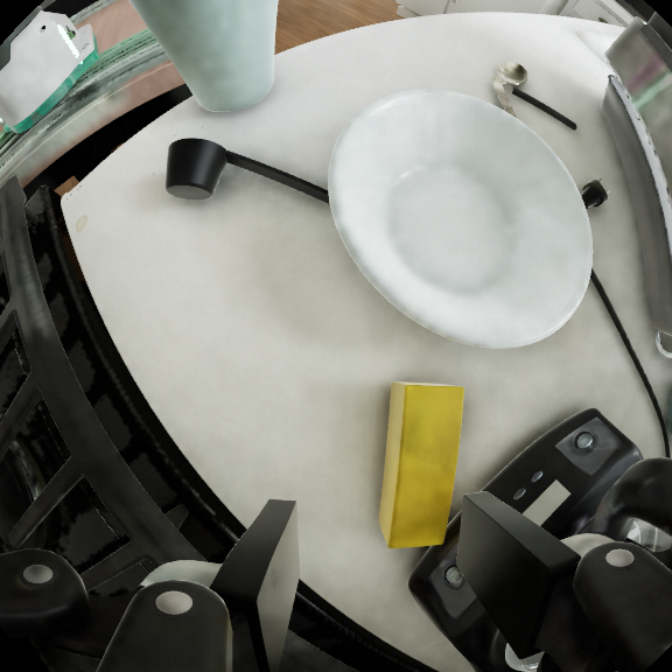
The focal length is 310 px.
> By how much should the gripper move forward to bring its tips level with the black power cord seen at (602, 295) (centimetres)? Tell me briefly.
8.6 centimeters from the fingertips.
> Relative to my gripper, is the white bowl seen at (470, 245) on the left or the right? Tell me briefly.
Right.
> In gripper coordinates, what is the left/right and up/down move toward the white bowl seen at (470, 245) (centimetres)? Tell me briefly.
Move 6.0 centimeters to the right and 11.0 centimeters up.
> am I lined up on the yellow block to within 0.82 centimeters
no
